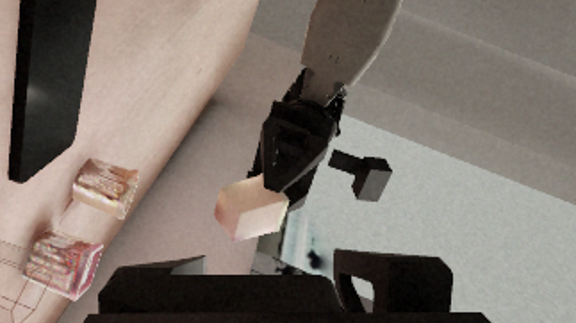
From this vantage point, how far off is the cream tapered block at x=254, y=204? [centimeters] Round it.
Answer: 36
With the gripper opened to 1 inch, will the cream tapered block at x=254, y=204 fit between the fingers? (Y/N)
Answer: N
